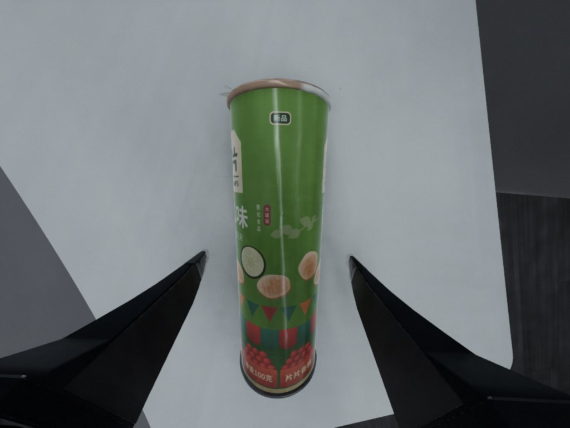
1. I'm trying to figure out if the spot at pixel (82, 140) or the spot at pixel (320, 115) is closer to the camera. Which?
The spot at pixel (320, 115).
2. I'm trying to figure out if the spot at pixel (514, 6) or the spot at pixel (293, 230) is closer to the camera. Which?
The spot at pixel (293, 230).
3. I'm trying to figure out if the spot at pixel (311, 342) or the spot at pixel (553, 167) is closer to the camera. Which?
The spot at pixel (311, 342).
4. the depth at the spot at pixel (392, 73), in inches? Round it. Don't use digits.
Six inches.
